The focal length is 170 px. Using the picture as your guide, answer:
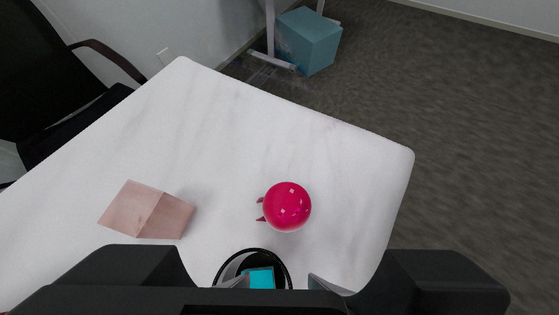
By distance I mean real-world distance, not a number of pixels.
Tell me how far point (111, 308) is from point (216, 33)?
1.75 metres

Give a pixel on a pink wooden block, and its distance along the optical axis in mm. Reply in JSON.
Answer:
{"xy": [135, 217], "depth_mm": 219}

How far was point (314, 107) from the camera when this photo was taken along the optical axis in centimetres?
138.3

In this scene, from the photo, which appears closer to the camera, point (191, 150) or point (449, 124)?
point (191, 150)

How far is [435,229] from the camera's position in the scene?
3.194 feet

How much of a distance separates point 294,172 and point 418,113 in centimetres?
150.5

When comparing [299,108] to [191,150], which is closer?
[191,150]

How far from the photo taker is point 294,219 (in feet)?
0.82

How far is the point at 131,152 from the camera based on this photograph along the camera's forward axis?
37.7 cm

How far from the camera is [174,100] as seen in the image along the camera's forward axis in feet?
1.47

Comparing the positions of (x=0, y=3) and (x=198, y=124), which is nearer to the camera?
(x=198, y=124)

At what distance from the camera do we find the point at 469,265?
0.04 m

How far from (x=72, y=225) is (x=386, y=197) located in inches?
22.94

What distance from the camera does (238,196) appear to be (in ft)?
1.09

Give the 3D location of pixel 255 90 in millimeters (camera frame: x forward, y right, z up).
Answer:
(464, -65, 180)

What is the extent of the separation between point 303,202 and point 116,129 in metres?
0.46

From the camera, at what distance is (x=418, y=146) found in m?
1.22

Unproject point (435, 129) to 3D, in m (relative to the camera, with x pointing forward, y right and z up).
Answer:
(1.285, 1.160, 0.208)
